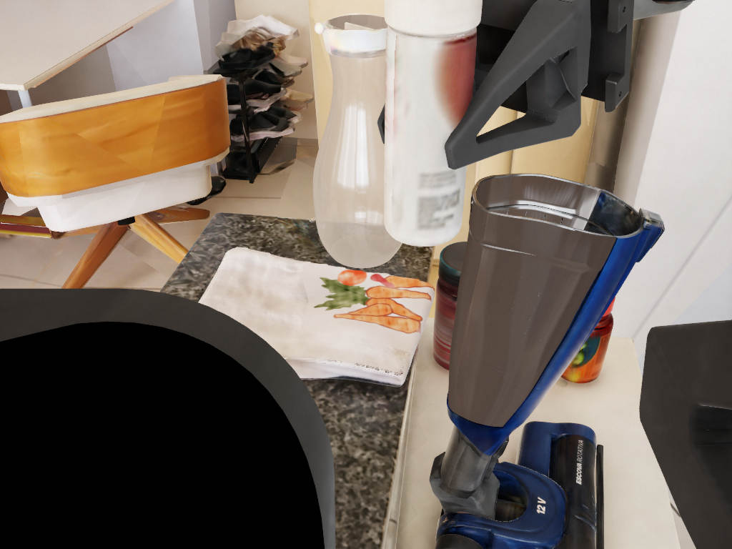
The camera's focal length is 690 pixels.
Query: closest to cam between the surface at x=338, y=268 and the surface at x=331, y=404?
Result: the surface at x=331, y=404
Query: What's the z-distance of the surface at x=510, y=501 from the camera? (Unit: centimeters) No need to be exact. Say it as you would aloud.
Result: sixty-three centimetres
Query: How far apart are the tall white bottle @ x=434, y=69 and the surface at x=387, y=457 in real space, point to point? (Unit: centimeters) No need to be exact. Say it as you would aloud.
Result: thirty-one centimetres
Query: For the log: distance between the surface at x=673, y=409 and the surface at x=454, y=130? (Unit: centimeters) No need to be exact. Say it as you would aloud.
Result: twenty-two centimetres
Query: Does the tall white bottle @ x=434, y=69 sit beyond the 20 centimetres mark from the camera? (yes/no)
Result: yes
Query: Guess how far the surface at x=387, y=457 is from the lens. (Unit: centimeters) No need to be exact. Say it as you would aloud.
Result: fifty centimetres
